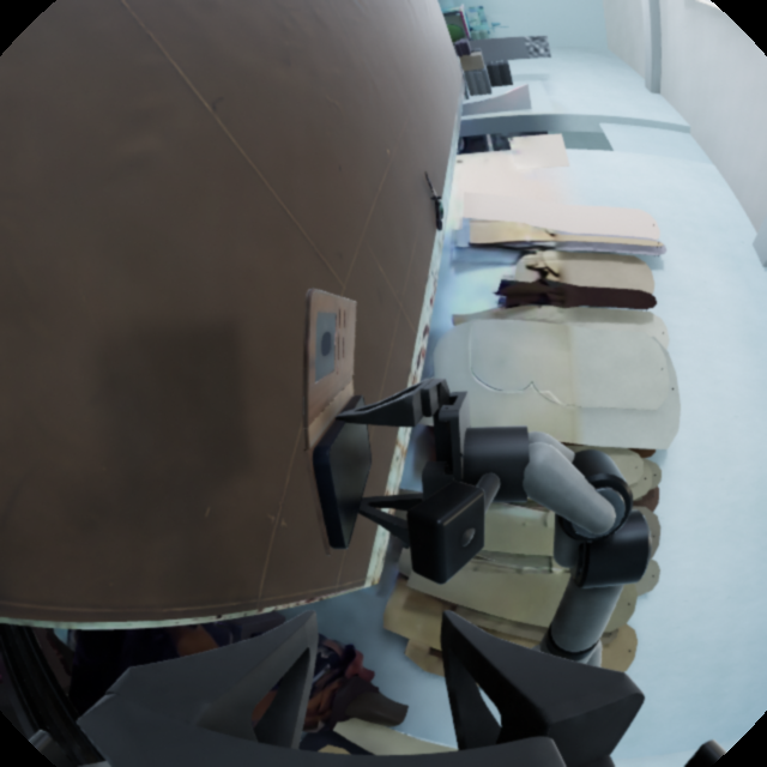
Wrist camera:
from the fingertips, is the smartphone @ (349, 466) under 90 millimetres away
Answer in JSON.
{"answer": false}
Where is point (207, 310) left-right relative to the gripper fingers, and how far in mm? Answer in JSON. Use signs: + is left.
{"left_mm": 196}
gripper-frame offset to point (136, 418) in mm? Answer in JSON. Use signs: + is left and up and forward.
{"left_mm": 236, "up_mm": 55, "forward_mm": 173}
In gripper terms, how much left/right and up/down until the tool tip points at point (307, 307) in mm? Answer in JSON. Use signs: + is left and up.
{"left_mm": 41, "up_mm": 129}
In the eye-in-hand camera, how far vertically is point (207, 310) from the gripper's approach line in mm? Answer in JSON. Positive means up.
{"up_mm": 172}
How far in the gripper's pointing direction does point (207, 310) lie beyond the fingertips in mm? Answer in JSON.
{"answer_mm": 247}
